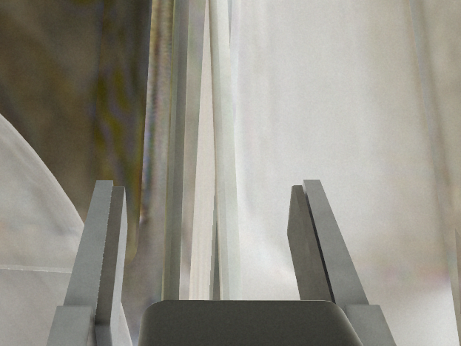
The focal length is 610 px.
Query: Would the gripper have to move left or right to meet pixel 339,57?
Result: Going by the photo, right.
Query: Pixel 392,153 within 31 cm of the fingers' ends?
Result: yes
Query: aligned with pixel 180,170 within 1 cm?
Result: no
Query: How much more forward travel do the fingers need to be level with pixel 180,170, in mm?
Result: About 44 mm.
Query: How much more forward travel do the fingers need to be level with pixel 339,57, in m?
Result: Pixel 339,57: 0.123 m.
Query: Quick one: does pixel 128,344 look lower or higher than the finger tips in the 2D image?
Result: In the 2D image, pixel 128,344 appears lower than the finger tips.
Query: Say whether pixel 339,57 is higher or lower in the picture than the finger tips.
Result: In the picture, pixel 339,57 appears higher than the finger tips.
